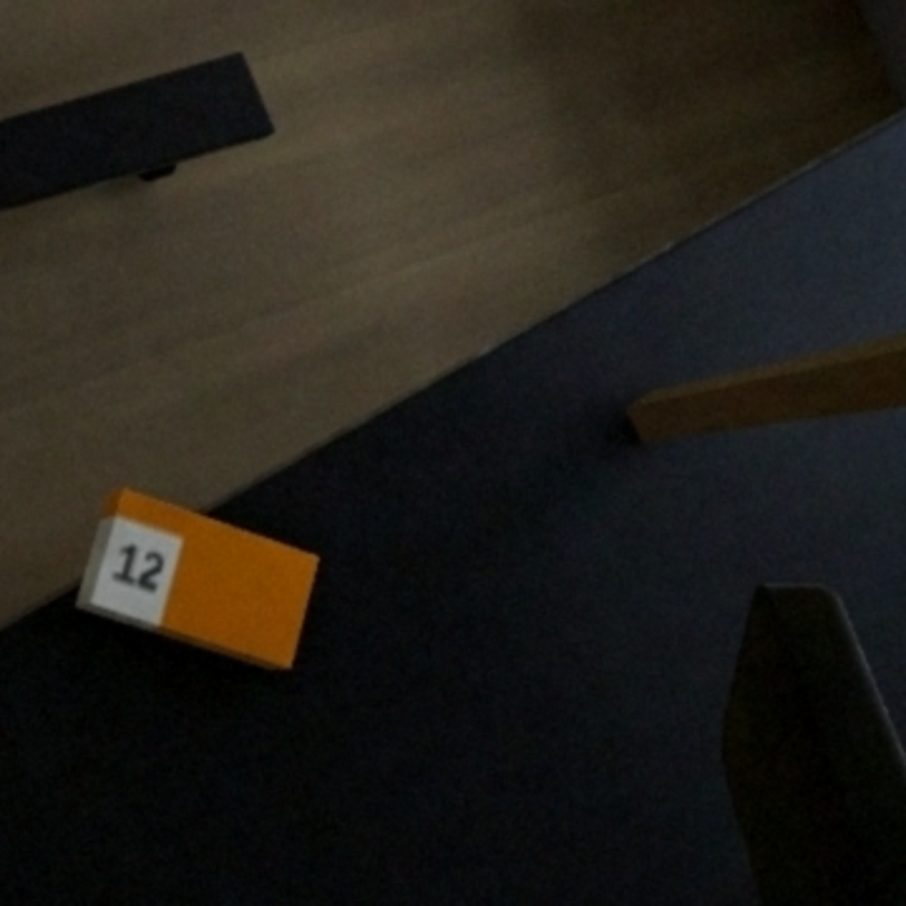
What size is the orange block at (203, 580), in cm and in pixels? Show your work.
Physical size ≈ 9.8 cm
Edge pixels: (93, 545), (304, 613)
Size in the image = √((304 - 93)² + (613 - 545)²) = 222 px
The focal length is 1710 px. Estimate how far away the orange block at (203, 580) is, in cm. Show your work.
Distance from the camera = focal length × physical size / size in the image = 1710 × 9.8 / 222 = 75.5 cm
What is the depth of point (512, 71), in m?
1.362
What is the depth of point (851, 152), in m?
0.943
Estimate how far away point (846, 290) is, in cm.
92.8
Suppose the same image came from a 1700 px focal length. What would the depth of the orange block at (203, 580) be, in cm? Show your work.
Distance from the camera = focal length × physical size / size in the image = 1700 × 9.8 / 222 = 75.0 cm
